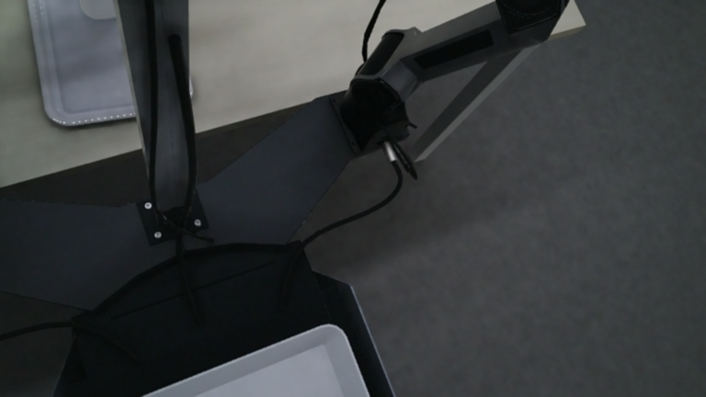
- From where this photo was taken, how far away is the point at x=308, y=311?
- 809 mm.
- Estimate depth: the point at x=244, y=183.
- 818 mm.
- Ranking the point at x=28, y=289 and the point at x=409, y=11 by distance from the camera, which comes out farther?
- The point at x=409, y=11.
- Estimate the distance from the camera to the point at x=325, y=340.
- 791 mm.
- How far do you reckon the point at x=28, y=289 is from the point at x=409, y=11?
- 688 mm.
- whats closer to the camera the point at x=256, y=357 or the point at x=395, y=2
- The point at x=256, y=357.
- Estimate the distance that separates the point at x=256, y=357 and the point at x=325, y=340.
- 96 mm.
